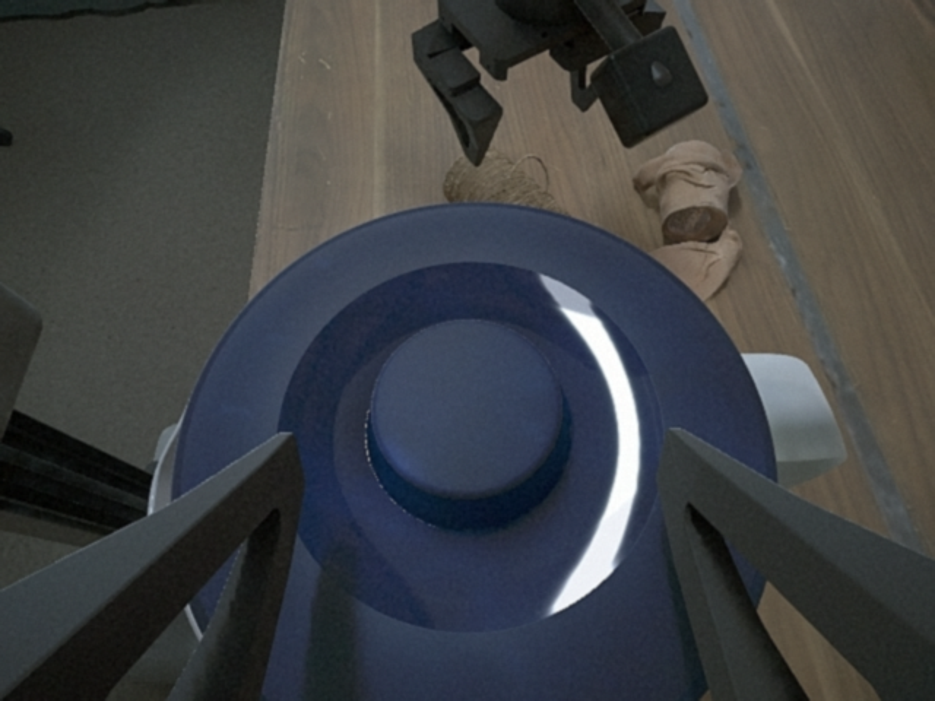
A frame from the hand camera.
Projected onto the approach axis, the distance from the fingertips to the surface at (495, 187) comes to 38 cm.
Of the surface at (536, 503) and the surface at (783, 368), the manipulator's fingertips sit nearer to the surface at (536, 503).
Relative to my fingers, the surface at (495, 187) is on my right.
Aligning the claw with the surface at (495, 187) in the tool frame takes 2 cm right and 5 cm down.
